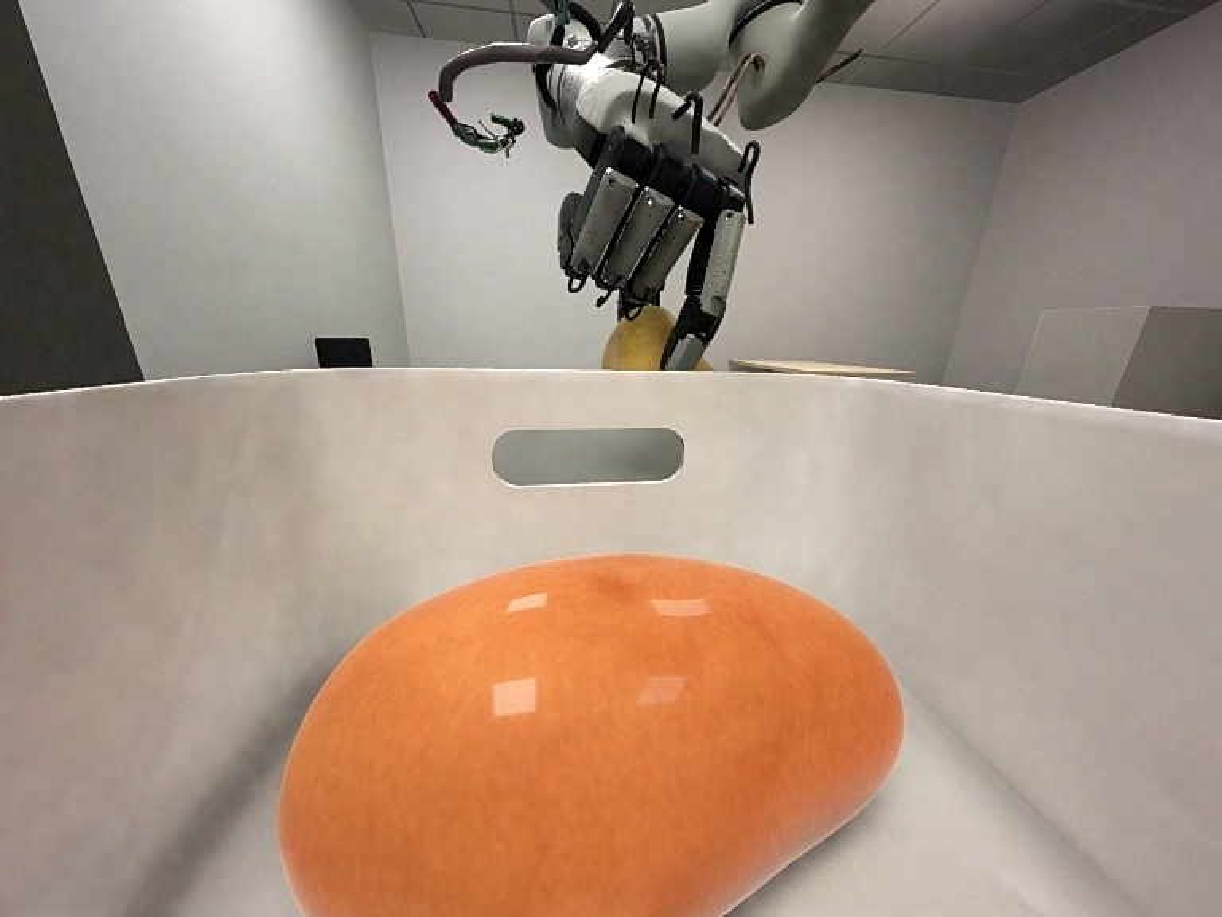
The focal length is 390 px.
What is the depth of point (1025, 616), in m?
0.09
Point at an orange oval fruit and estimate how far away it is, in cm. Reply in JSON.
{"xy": [441, 726], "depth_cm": 5.3}
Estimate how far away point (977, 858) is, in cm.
8.1
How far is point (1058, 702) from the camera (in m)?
0.08
